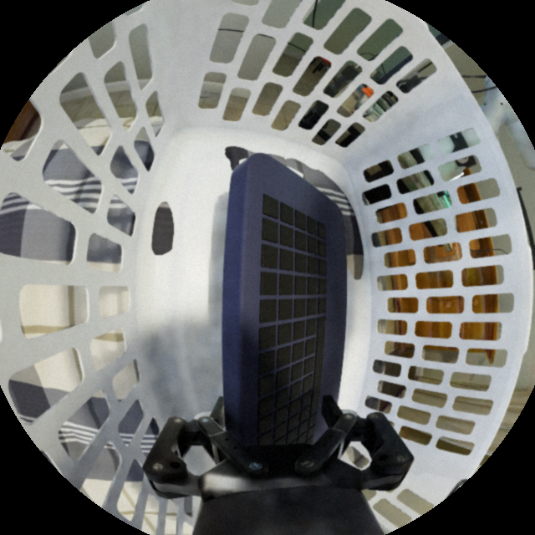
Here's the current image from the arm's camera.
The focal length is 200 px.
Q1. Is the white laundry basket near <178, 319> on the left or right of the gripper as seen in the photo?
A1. left

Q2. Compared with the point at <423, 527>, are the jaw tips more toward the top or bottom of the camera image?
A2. top

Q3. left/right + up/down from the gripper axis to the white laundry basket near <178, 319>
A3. left by 9.6 cm / up by 7.4 cm

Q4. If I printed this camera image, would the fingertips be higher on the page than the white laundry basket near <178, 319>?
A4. no

